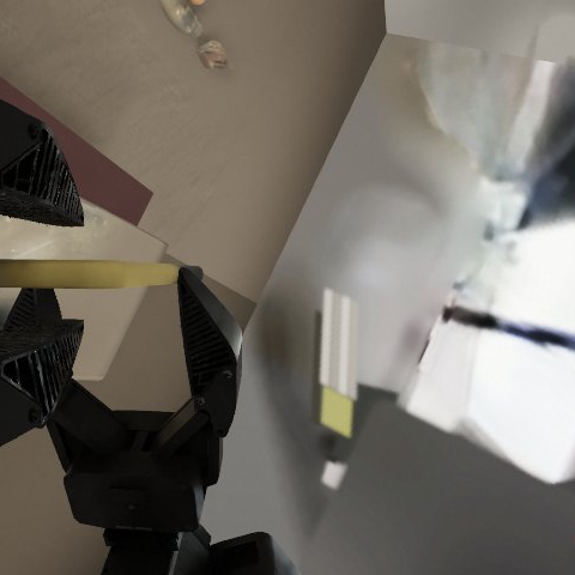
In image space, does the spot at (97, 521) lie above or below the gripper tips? below
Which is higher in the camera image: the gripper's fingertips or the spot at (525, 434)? the gripper's fingertips
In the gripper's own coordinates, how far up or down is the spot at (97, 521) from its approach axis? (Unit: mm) down by 154 millimetres
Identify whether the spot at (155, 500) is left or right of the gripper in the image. right
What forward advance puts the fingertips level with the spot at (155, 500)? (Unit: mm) approximately 71 millimetres
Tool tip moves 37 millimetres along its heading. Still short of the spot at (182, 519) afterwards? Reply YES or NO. YES
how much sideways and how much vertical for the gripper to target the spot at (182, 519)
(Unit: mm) right by 27 millimetres, down by 147 millimetres
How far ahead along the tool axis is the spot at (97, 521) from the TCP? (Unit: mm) approximately 81 millimetres
